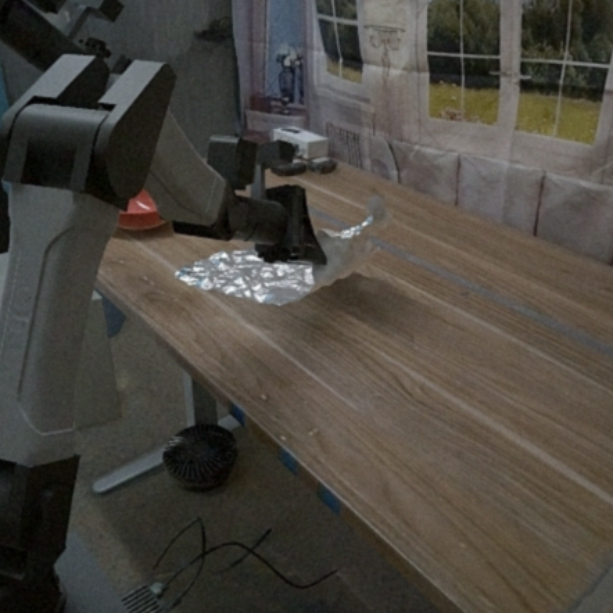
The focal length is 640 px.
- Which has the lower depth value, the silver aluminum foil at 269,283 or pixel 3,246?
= silver aluminum foil at 269,283
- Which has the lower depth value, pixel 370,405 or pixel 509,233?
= pixel 370,405
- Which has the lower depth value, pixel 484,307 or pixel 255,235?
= pixel 255,235
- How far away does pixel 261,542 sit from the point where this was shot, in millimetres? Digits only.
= 1609
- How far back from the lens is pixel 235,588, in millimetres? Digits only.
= 1494
